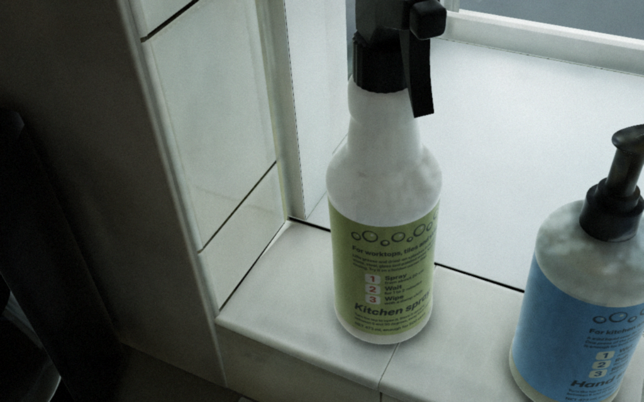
> Give me the difference in range between the kitchen spray bottle located at 373,256 and the spot at pixel 142,48, the first being farther.
about 0.054 metres
> the camera and the spot at pixel 336,385 more than 1 metre apart? Answer yes or no.
no
> At what distance from the camera does the spot at pixel 483,203 appear?
about 0.535 metres
> Please tell me the depth of the spot at pixel 294,244 as seen from the camera.
about 0.518 metres
> Length of the straight line joining the spot at pixel 502,203 and the spot at pixel 291,365?
about 0.211 metres
> What's the distance to the spot at pixel 291,365 from the camera position?
about 0.461 metres
> Determine whether the spot at pixel 221,156 is positioned farther from the camera than the spot at pixel 502,203. Answer yes or no.
no
> Give me the direct distance from the spot at pixel 483,203 to the kitchen spray bottle located at 373,256.
about 0.185 metres
